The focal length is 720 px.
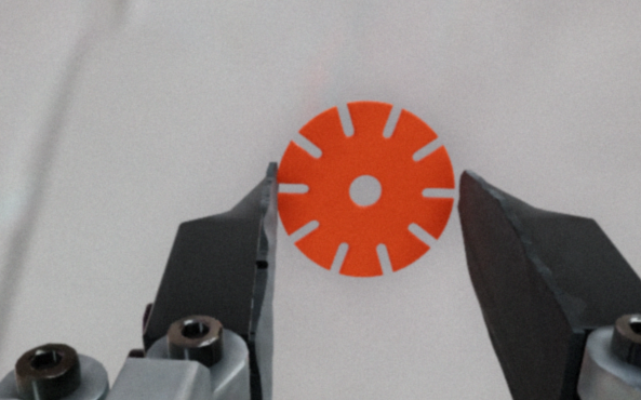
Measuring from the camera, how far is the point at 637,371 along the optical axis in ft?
0.224

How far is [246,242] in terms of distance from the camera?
9.3 cm

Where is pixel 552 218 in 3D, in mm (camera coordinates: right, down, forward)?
(32, 3, 99)

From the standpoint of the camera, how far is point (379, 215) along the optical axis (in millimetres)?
134

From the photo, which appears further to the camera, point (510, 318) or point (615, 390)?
point (510, 318)

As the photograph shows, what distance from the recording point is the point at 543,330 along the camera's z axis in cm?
8.3

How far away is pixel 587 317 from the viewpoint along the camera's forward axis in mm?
77

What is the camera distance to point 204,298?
81mm

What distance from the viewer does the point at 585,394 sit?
0.072 meters

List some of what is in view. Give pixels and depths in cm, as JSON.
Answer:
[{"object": "orange notched disc", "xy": [331, 190], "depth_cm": 13.3}]

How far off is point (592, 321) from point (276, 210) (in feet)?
0.215

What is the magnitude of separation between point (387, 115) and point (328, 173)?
0.015 m

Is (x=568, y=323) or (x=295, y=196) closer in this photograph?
(x=568, y=323)

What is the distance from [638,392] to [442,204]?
0.232ft

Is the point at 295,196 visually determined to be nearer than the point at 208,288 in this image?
No

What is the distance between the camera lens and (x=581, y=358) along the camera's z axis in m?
0.077

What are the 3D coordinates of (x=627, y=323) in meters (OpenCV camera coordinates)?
(0.030, 0.012, 0.070)
